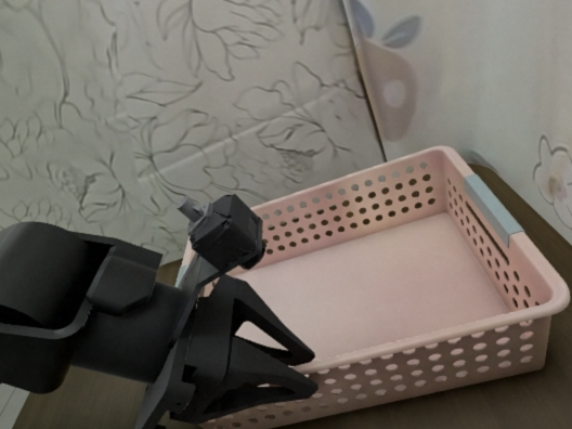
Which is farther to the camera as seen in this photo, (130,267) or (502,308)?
(502,308)

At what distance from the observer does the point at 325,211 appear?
1.412 feet

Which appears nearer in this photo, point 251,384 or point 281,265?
point 251,384

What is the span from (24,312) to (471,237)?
0.354 meters

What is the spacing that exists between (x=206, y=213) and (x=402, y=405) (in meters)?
0.225

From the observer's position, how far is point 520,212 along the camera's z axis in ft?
1.310

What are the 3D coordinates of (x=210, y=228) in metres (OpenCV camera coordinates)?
(-0.034, 0.006, 0.175)

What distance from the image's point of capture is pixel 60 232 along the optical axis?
21.7 cm

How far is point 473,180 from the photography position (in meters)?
0.333

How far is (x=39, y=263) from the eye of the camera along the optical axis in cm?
19.7

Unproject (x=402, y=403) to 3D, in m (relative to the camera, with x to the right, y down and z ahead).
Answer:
(0.090, 0.146, 0.297)

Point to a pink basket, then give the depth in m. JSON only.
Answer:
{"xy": [340, 301], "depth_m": 0.390}

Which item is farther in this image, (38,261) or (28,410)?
(28,410)

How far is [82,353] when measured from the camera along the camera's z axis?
0.648 ft

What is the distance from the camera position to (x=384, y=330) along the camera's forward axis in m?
0.347

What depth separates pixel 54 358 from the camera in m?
0.186

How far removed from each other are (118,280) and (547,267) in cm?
25.9

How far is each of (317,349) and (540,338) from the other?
0.581ft
